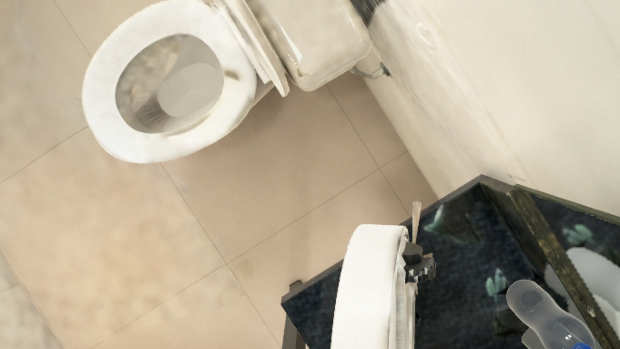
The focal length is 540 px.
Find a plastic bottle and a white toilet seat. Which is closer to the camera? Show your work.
Plastic bottle: at (561, 326), depth ≈ 76.4 cm
White toilet seat: at (223, 46), depth ≈ 132.6 cm
Comparison: 76.4 < 132.6
Closer to the camera: plastic bottle
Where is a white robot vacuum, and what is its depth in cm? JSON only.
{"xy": [379, 297], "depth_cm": 63.9}
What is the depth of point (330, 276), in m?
0.956
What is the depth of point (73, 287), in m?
1.821
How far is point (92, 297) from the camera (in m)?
1.822
